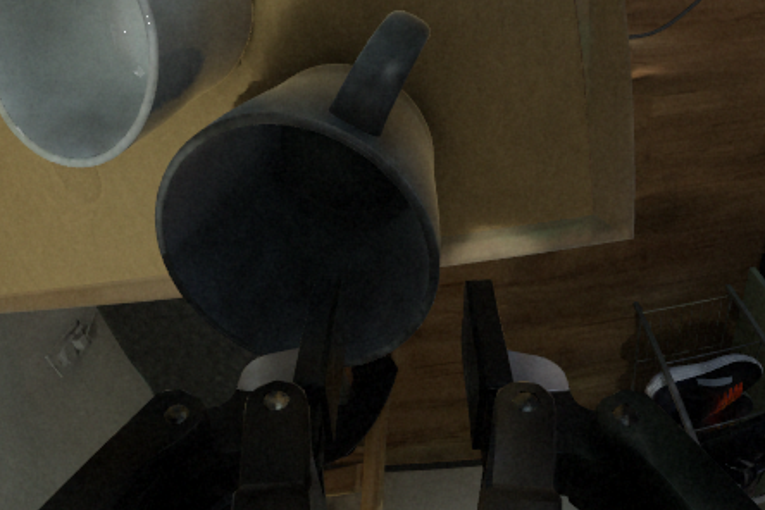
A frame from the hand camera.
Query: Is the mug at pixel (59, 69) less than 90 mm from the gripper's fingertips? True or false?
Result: False.
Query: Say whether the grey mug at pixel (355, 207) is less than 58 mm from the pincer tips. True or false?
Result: False.
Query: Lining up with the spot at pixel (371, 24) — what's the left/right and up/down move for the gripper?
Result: 14 mm left and 63 mm up to line up with the spot at pixel (371, 24).
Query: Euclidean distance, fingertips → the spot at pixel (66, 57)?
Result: My estimate: 163 mm.
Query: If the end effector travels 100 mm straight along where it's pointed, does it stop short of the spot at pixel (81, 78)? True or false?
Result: False.
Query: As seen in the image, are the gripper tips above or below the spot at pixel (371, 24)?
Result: The gripper tips appear below the spot at pixel (371, 24) in the image.
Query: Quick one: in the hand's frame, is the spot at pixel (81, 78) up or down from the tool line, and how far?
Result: That's 56 mm up, gripper frame.
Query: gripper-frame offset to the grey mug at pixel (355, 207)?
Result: In gripper coordinates, the offset from the fingertips to the grey mug at pixel (355, 207) is 24 mm left, 20 mm down and 98 mm forward.
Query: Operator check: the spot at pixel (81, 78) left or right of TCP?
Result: It's left for the spot at pixel (81, 78).
